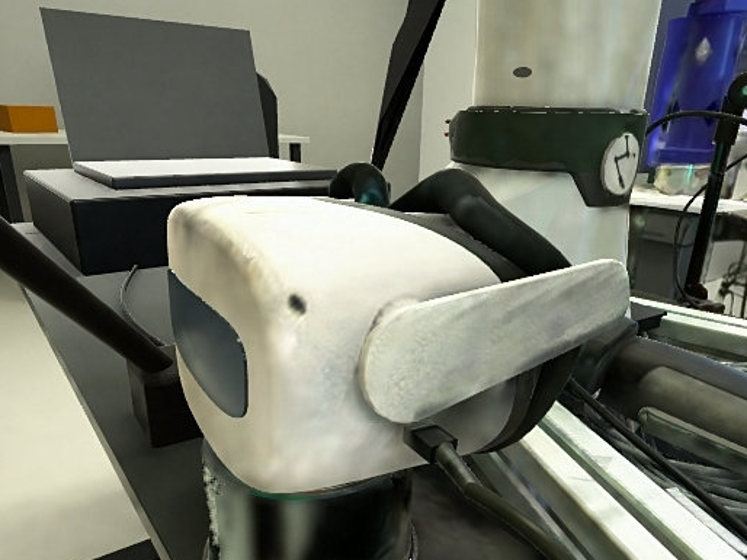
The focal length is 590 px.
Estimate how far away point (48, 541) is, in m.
1.28
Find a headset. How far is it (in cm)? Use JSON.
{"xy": [401, 373], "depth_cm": 16.3}
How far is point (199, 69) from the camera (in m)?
1.00
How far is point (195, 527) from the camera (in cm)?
28.4
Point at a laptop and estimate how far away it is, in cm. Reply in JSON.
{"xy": [196, 86], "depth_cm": 100.1}
